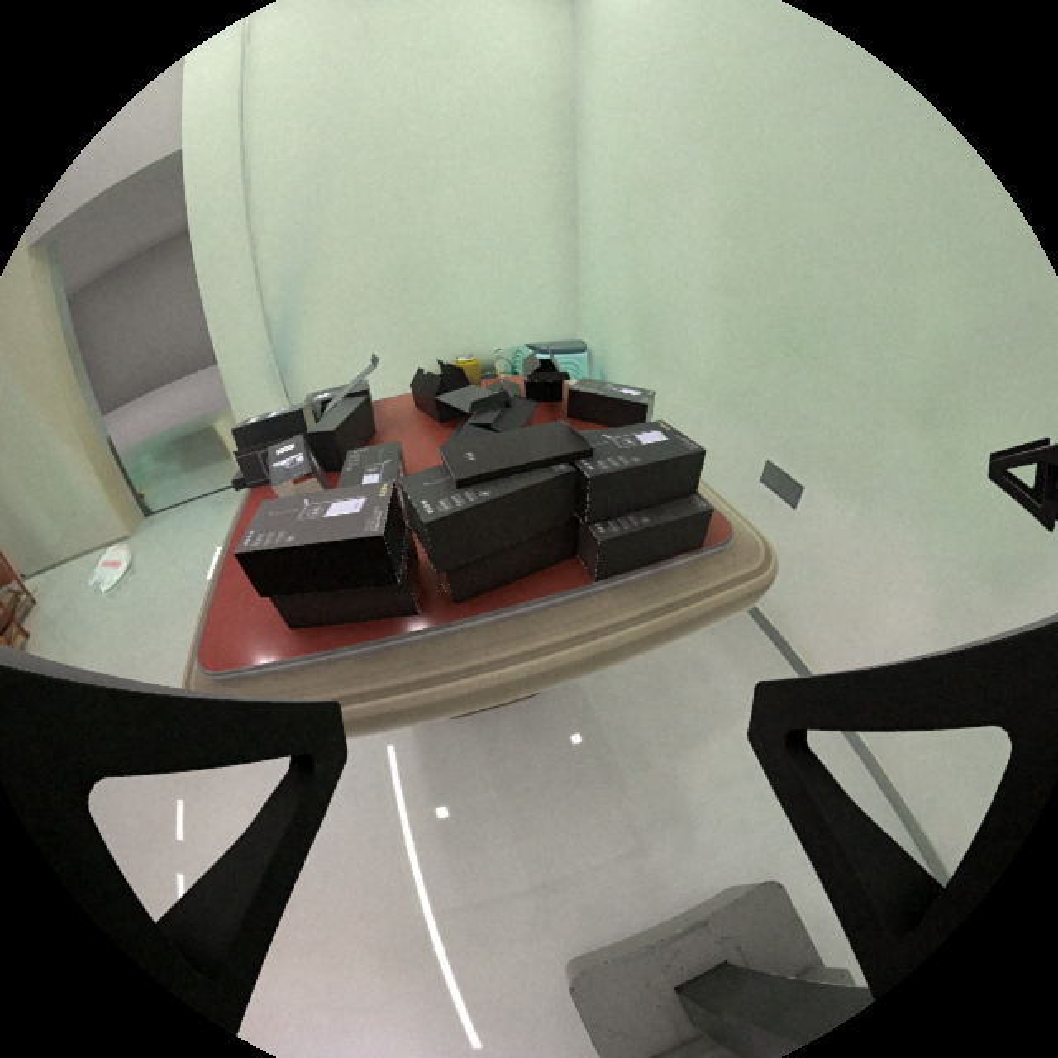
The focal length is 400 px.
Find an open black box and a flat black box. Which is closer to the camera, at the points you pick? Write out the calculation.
Open black box: pixel (546, 389), depth: about 94.5 cm
Flat black box: pixel (463, 471), depth: about 42.6 cm
Depths: 42.6 < 94.5
Closer: flat black box
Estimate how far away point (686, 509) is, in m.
0.500
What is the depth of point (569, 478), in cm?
44.9
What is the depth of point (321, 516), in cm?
39.4
